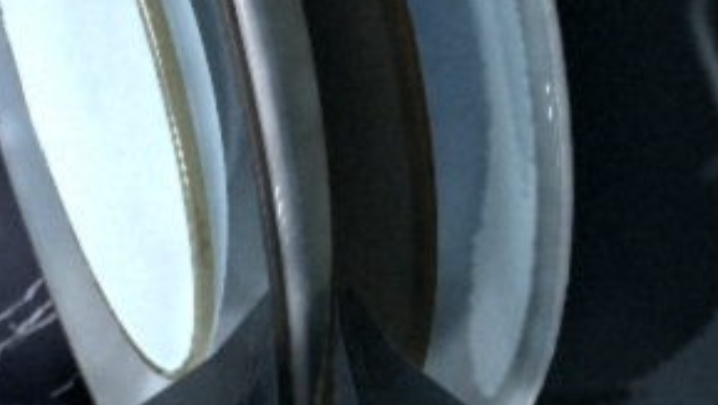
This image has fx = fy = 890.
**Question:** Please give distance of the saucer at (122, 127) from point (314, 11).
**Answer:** 3.0 inches.

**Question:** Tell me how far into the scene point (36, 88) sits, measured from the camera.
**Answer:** 10.1 inches.

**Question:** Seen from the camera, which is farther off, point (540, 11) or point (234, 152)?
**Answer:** Point (234, 152).

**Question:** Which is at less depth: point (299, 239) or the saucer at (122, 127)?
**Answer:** Point (299, 239).

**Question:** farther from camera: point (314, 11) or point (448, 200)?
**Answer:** Point (448, 200).

